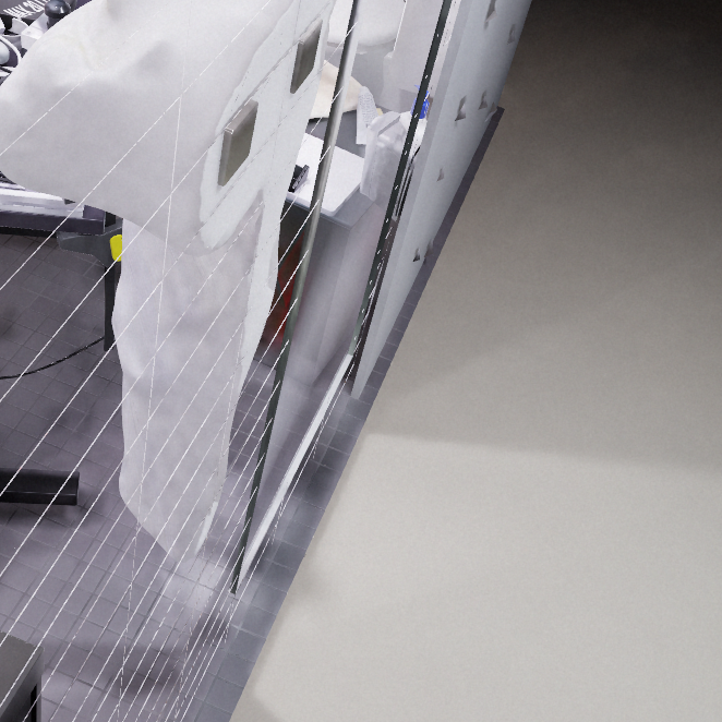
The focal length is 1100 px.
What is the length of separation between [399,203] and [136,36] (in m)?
1.287

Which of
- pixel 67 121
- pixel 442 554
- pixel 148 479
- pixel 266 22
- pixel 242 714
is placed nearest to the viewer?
pixel 67 121

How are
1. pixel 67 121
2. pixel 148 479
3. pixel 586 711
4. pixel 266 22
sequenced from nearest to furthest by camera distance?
pixel 67 121
pixel 266 22
pixel 148 479
pixel 586 711

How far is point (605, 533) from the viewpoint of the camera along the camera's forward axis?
229.8cm

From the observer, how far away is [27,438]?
6.930ft

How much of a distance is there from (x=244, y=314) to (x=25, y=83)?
374 millimetres

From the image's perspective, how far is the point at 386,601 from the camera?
207.6 centimetres

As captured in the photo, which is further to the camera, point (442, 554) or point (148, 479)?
point (442, 554)

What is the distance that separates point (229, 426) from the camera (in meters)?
1.223

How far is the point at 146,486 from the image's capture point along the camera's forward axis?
1261 mm

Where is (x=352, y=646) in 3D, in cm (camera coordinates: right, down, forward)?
(-1.6, 50.9, 199.6)

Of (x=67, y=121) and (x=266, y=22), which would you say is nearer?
(x=67, y=121)

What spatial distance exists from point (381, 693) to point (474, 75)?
3.984ft

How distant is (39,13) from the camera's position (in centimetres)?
162.5

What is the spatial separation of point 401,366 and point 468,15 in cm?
96.7

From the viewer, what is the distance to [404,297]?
256.2cm

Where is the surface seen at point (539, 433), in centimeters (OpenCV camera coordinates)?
(39.2, 15.9, 246.2)

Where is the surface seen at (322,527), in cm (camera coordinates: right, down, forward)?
(-7.6, 32.4, 216.4)

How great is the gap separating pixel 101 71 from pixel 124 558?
1.392 metres

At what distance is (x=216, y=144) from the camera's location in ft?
2.484

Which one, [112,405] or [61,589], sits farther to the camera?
[112,405]

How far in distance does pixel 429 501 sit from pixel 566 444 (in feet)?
1.247

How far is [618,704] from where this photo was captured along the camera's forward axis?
2026 millimetres
